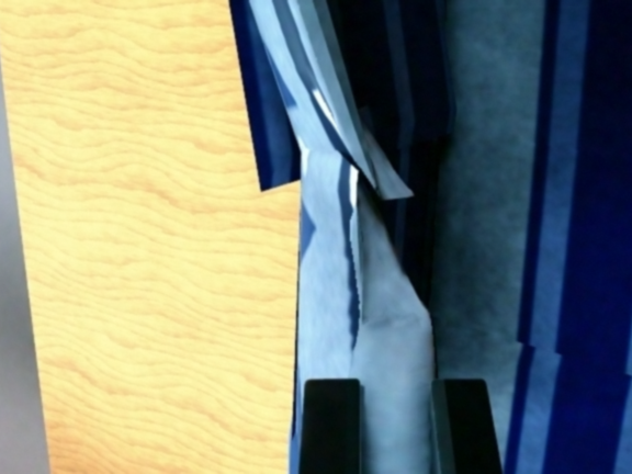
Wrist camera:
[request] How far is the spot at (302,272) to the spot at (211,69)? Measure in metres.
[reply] around 0.139 metres
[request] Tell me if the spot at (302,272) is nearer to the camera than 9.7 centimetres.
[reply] no
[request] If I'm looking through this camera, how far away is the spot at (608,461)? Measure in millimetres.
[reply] around 265 millimetres
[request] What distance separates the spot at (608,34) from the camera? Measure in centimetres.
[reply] around 23.9 centimetres
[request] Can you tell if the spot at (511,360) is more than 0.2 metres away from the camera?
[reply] yes
